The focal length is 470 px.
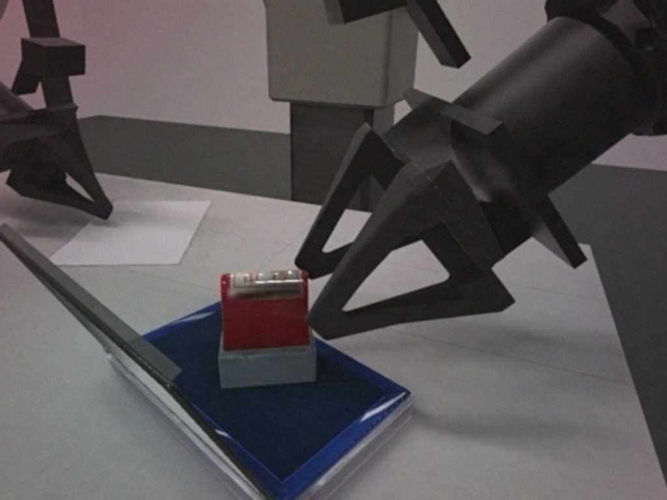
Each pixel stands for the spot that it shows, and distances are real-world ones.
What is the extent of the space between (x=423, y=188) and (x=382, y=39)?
449 millimetres

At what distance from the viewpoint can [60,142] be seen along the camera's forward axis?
400mm

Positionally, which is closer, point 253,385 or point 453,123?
point 453,123

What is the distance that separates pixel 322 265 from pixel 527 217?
4.10 inches

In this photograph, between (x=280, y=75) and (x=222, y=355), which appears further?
(x=280, y=75)

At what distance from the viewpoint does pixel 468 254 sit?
0.168 m

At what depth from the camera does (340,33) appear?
56.0 cm

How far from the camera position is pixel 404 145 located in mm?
189

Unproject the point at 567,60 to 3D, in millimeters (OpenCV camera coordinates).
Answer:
(86, -70, 172)

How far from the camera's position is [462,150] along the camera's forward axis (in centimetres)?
19.9

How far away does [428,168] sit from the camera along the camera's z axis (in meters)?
0.158

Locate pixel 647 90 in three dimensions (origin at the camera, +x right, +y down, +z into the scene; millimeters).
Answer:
(117, -59, 175)

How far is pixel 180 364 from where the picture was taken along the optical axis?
0.778ft

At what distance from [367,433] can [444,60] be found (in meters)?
0.157

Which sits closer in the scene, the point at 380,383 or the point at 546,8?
the point at 546,8

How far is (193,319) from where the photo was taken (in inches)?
10.80

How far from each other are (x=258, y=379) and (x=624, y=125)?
0.187 meters
